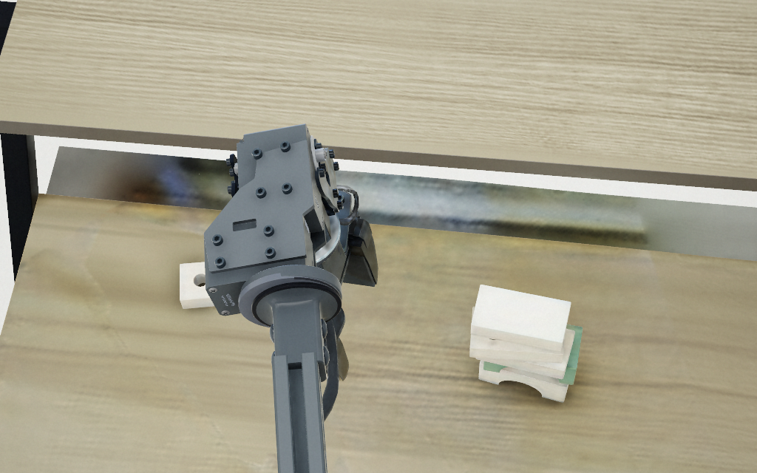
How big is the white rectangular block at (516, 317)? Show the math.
Real span ~ 5.8 cm
Edges: (474, 309), (566, 327)
Span in the image = sqrt((566 - 474)**2 + (327 - 309)**2) = 94 px
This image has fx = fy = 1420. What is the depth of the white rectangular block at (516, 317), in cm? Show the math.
Depth = focal length * real span / span in the image = 1420 * 5.8 / 94 = 87.6 cm
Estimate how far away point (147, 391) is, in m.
0.99
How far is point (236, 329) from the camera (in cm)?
100.6
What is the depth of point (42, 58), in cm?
95.8
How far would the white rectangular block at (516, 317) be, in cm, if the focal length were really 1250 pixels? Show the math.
Depth = focal length * real span / span in the image = 1250 * 5.8 / 94 = 77.1 cm
